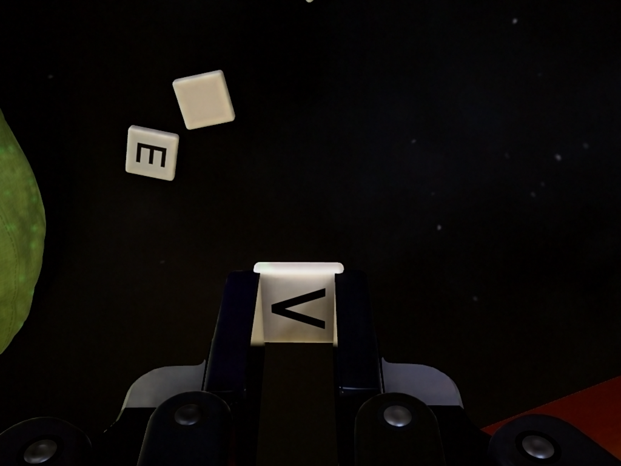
Looking at pixel column 122, row 70 and pixel column 384, row 273, the one further back is pixel column 384, row 273.
The camera is separated from pixel column 367, row 101 by 0.223 m.
The estimated depth of pixel column 564, row 85 from the camera is 0.219 m.
